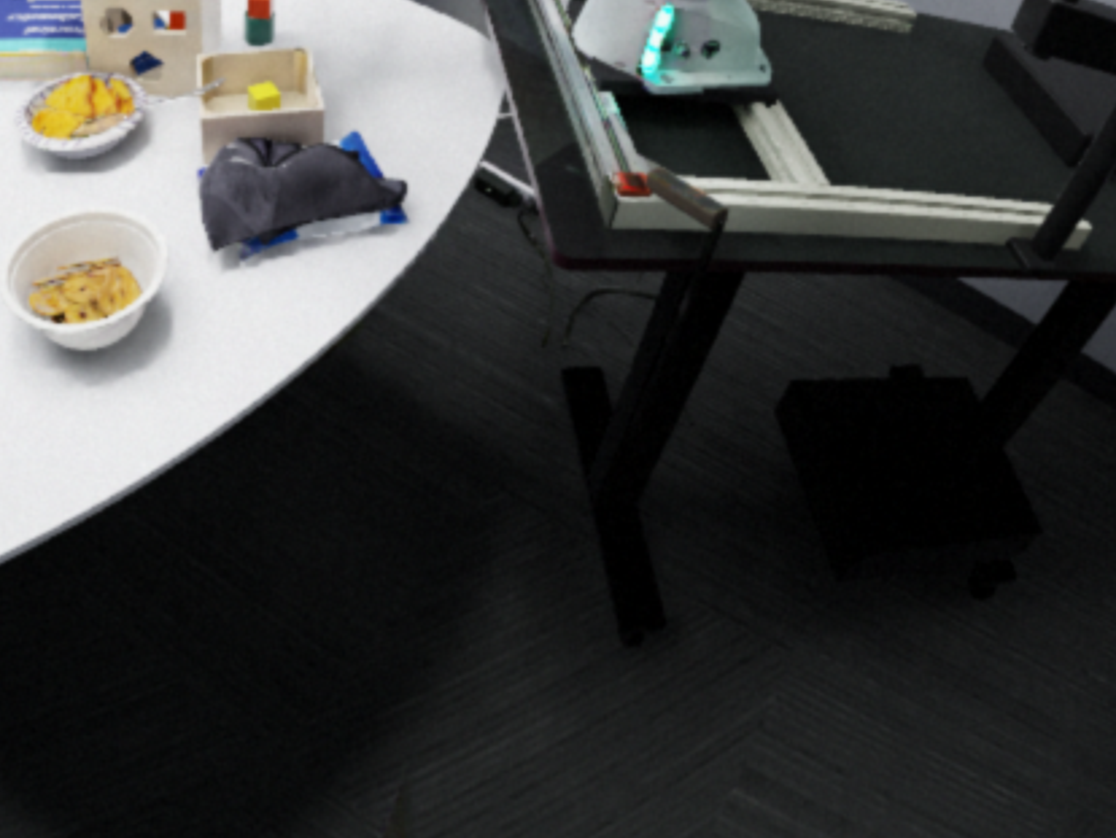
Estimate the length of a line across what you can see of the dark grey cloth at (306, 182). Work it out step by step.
True size ≈ 16.9 cm
Endpoints: (199, 199), (371, 173)
Apparent size = √((371 − 199)² + (199 − 173)²) = 174 px
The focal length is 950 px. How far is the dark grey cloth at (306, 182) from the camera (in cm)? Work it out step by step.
Depth = focal length × true size ÷ apparent size = 950 × 16.9 ÷ 174 = 92.3 cm
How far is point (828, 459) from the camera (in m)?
1.581
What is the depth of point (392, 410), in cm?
176.4
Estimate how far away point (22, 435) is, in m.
0.710
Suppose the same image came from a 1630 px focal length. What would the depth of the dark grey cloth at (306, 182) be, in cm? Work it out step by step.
Depth = focal length × true size ÷ apparent size = 1630 × 16.9 ÷ 174 = 158.3 cm
